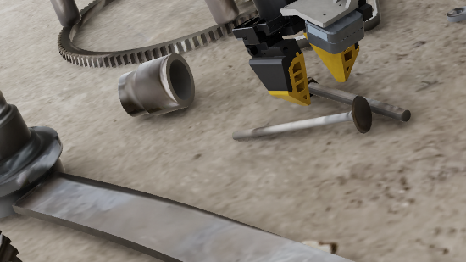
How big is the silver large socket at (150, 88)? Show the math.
True size: about 8.8 cm
Opposite edges: (119, 98), (192, 76)
Apparent size = sqrt((192 - 119)^2 + (98 - 76)^2) = 76 px
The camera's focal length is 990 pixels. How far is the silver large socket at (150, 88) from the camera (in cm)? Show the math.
Distance = focal length * true size / apparent size = 990 * 8.8 / 76 = 114.6 cm
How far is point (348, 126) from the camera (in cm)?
93.7
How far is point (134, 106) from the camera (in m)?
1.100
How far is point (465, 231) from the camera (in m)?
0.727
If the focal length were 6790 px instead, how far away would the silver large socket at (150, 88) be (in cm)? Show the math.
Distance = focal length * true size / apparent size = 6790 * 8.8 / 76 = 786.2 cm
